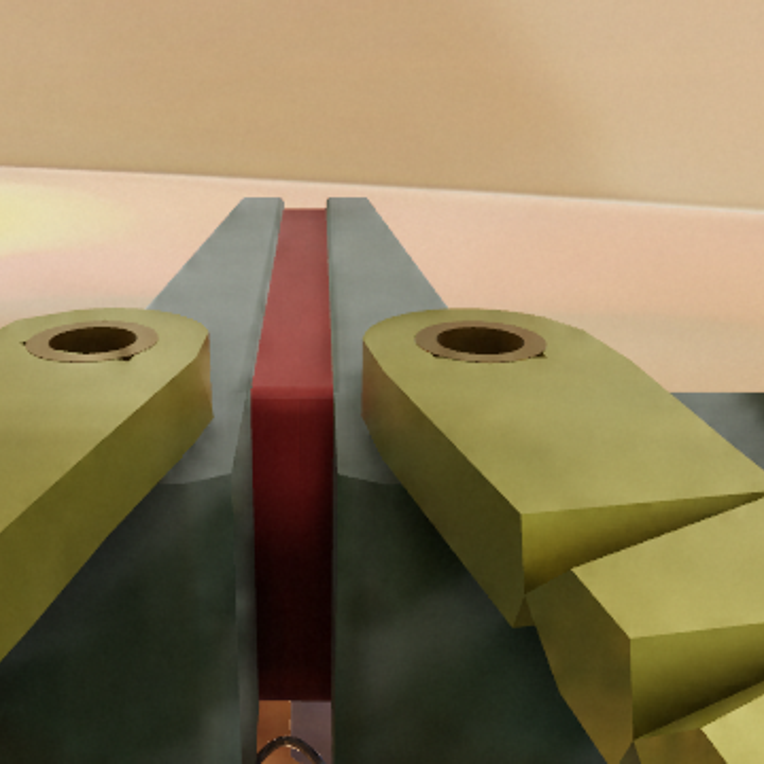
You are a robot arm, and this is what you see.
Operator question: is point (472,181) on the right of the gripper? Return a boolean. true
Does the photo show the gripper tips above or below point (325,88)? below
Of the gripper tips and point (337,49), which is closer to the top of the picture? point (337,49)
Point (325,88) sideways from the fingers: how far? right by 0.1 inches
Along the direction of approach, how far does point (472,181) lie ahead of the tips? roughly 2.4 inches
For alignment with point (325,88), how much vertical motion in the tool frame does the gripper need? up by 0.8 inches
